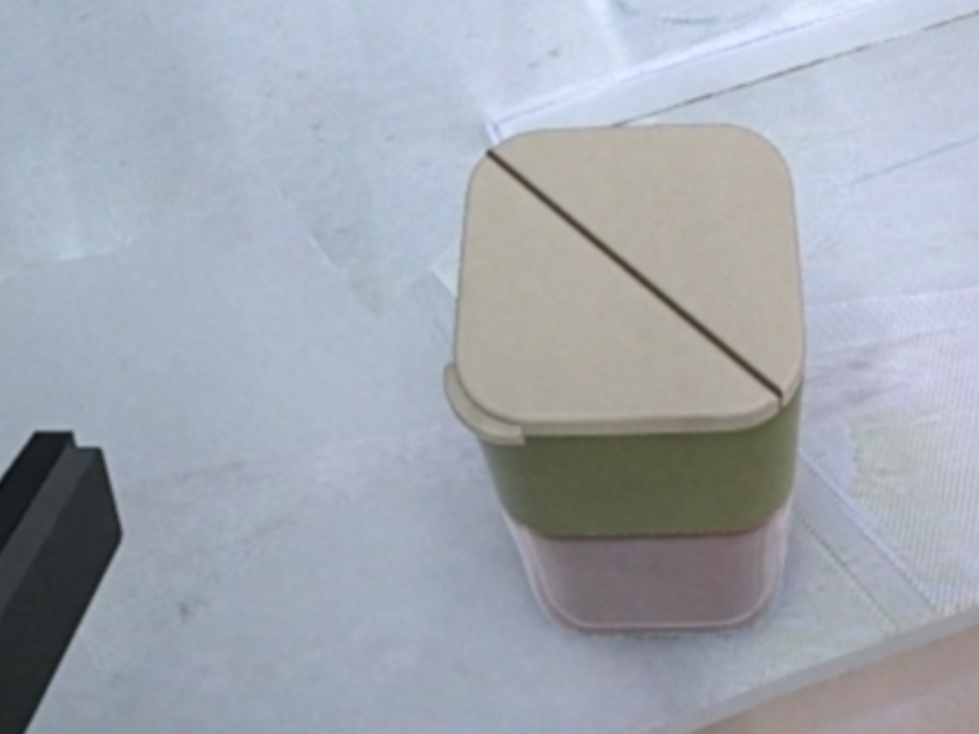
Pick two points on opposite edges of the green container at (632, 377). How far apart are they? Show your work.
True size ≈ 5.9 cm
Opposite edges: (443, 381), (803, 381)
Size in pixels = 803 - 443 = 360 px
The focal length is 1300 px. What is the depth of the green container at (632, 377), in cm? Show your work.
Depth = focal length × true size / size in pixels = 1300 × 5.9 / 360 = 21.3 cm
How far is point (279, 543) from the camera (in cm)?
32.9
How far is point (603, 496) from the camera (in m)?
0.233
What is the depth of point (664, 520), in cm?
24.3
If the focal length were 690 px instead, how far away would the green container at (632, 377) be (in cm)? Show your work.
Depth = focal length × true size / size in pixels = 690 × 5.9 / 360 = 11.3 cm
